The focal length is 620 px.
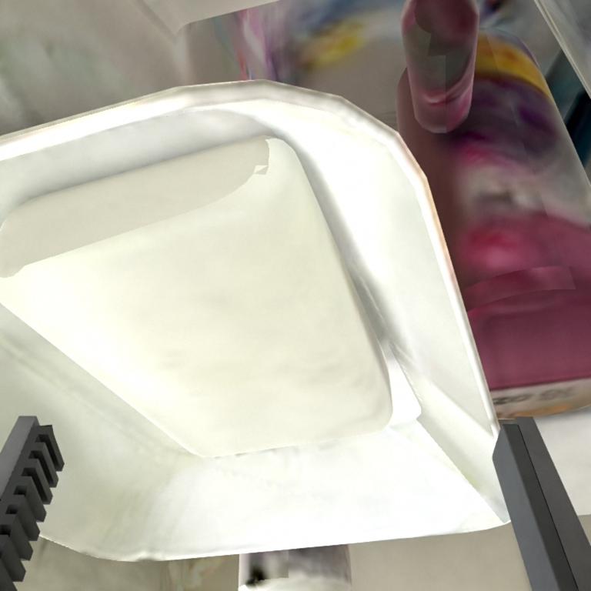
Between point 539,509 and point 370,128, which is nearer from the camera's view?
point 370,128

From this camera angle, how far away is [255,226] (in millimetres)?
127

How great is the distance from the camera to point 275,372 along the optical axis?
0.559 ft

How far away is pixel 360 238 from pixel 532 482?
6.2cm

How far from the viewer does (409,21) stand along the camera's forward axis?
18.2 cm

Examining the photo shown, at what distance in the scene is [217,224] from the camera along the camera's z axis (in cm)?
12.5

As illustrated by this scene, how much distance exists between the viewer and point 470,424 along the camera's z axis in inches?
7.55

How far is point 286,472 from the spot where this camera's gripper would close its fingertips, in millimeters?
151

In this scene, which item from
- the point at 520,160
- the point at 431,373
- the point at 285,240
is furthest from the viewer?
the point at 520,160

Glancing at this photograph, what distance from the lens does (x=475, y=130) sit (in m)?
0.252

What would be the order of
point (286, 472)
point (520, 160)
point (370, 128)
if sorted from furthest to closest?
point (286, 472) → point (520, 160) → point (370, 128)

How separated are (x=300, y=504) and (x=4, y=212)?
0.181 metres

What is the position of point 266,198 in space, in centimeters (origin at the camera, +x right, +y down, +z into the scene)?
(-0.6, -1.9, 12.5)

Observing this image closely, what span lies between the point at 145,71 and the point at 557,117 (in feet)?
0.577

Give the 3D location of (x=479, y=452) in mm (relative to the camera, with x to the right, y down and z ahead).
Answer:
(63, 54, 216)

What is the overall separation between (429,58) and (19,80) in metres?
0.114

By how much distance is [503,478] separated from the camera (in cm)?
12.6

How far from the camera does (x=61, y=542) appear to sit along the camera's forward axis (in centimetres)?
26.3

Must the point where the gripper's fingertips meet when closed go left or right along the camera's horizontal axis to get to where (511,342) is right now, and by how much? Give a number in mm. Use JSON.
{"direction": "right", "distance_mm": 77}

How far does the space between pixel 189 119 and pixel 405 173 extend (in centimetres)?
5.7

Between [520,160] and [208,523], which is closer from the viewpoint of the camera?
[520,160]

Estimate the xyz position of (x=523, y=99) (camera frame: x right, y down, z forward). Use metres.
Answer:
(0.096, -0.082, 0.262)

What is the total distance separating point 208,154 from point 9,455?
7.3 centimetres

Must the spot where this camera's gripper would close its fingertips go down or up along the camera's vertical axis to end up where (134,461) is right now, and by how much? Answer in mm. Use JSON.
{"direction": "down", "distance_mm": 41}

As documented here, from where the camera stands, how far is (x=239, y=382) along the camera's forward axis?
174mm

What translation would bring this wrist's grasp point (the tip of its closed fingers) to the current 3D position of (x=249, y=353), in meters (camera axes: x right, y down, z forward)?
(-0.008, -0.015, 0.031)

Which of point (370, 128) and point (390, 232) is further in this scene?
point (390, 232)
